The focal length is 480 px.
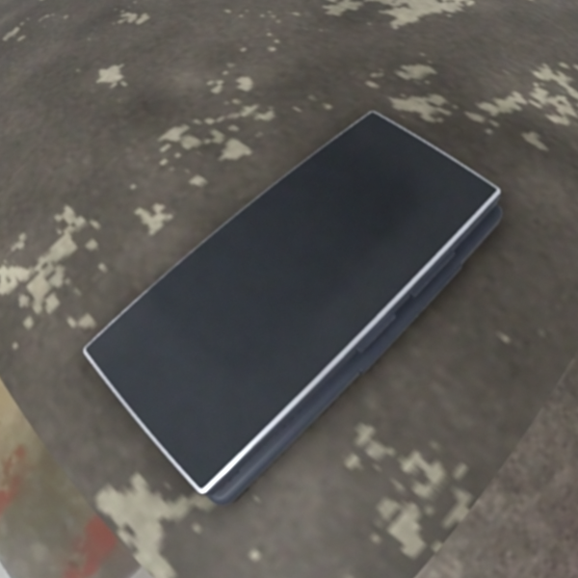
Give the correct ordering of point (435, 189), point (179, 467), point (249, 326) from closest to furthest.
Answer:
point (179, 467) < point (249, 326) < point (435, 189)

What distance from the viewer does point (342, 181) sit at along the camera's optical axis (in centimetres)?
19.7

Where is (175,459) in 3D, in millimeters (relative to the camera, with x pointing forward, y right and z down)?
(148, -38, 55)

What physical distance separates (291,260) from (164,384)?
65 mm

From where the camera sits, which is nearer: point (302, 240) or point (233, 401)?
point (233, 401)

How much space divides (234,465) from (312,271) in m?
0.07

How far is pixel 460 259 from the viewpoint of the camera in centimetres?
18.5

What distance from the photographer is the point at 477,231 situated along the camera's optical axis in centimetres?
19.0

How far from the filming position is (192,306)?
17.5cm

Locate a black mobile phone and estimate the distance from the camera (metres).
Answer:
(233, 370), 0.161 metres

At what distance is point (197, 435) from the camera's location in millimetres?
152

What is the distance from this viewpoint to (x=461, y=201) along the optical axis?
0.19 m

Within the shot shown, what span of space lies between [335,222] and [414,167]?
4.5 centimetres

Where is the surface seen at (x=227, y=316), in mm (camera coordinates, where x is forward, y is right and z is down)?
(172, -22, 10)

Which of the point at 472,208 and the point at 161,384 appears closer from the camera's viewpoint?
the point at 161,384

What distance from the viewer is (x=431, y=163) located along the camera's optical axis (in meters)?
0.20

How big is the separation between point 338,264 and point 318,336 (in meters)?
0.03

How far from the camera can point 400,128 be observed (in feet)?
0.69
